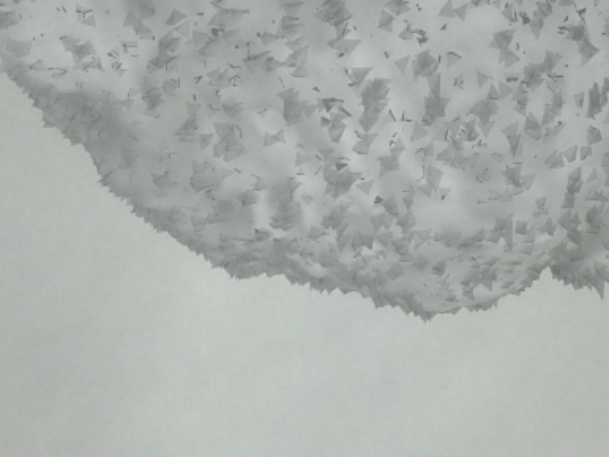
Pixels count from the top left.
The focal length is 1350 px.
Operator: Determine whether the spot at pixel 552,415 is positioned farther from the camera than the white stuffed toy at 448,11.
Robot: Yes
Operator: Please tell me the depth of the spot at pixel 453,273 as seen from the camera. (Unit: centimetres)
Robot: 20.3 cm
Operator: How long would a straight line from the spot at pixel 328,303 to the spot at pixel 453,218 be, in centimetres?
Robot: 22.5 cm
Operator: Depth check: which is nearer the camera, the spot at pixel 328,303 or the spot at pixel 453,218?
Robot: The spot at pixel 453,218
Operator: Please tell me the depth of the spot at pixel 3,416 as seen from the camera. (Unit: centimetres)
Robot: 42.8 cm
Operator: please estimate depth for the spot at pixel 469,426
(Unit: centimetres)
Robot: 43.2 cm
